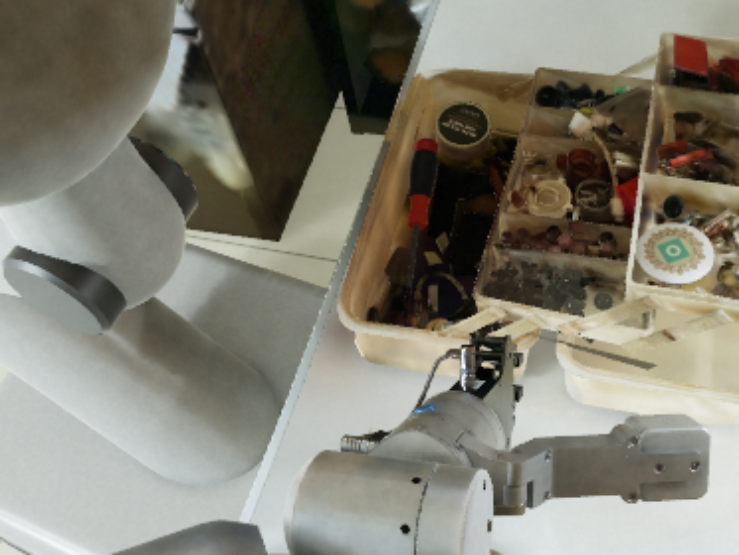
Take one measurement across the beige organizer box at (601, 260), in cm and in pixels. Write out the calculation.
True size ≈ 34.0 cm
Opposite edges: (584, 404), (624, 69)
Apparent size = √((624 − 584)² + (404 − 69)²) = 337 px
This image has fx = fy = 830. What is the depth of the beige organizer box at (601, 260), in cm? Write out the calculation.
Depth = focal length × true size ÷ apparent size = 830 × 34.0 ÷ 337 = 83.7 cm
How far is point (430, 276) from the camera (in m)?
0.840
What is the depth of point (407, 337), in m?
0.744
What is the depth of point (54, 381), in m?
0.947
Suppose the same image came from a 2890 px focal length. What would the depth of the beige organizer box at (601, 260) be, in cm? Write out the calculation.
Depth = focal length × true size ÷ apparent size = 2890 × 34.0 ÷ 337 = 291.6 cm
